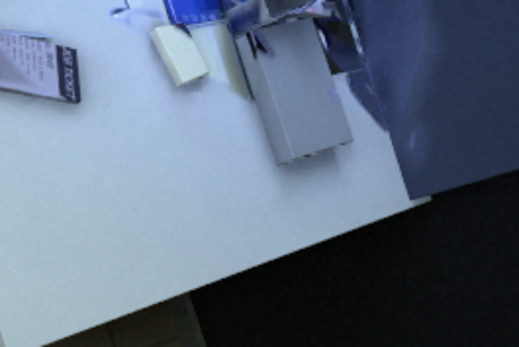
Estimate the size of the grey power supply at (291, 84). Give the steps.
True size ≈ 14.4 cm
Edge pixels: (271, 25), (315, 154)
Size in the image = √((315 − 271)² + (154 − 25)²) = 136 px
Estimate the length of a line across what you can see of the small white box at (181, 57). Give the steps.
True size ≈ 6.2 cm
Edge pixels: (166, 25), (193, 80)
Size in the image = √((193 − 166)² + (80 − 25)²) = 61 px
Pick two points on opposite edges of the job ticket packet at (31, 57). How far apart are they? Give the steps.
True size ≈ 6.5 cm
Edge pixels: (25, 95), (37, 31)
Size in the image = √((37 − 25)² + (95 − 31)²) = 65 px
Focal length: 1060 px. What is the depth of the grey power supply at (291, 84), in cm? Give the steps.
Depth = focal length × true size / size in the image = 1060 × 14.4 / 136 = 112.2 cm
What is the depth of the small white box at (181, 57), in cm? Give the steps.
Depth = focal length × true size / size in the image = 1060 × 6.2 / 61 = 107.7 cm
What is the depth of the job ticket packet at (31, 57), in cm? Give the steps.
Depth = focal length × true size / size in the image = 1060 × 6.5 / 65 = 106.0 cm
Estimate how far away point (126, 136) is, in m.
1.045
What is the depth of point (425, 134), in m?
1.163
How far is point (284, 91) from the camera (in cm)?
110.9
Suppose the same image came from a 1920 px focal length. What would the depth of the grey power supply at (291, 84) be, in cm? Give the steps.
Depth = focal length × true size / size in the image = 1920 × 14.4 / 136 = 203.3 cm
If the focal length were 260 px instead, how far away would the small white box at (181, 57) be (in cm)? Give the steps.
Depth = focal length × true size / size in the image = 260 × 6.2 / 61 = 26.4 cm
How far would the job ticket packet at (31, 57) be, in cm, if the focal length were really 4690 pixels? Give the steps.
Depth = focal length × true size / size in the image = 4690 × 6.5 / 65 = 469.0 cm
